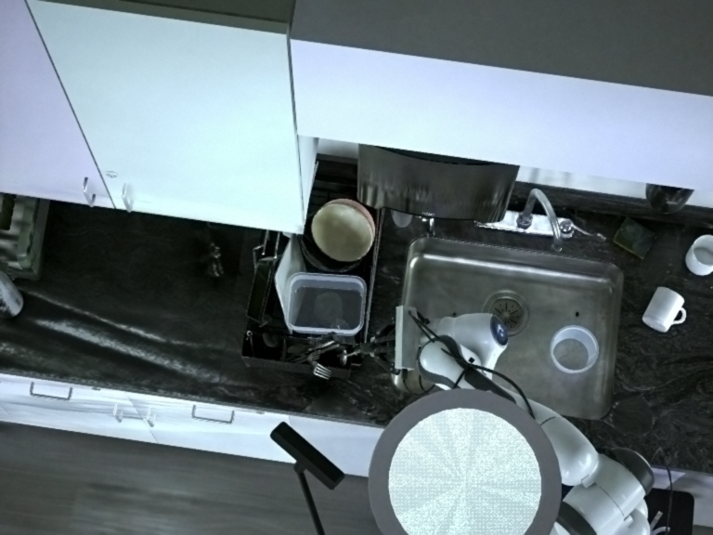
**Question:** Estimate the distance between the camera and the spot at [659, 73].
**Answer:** 2.36m

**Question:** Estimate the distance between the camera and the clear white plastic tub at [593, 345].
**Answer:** 3.80m

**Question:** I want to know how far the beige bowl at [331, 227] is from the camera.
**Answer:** 3.64m

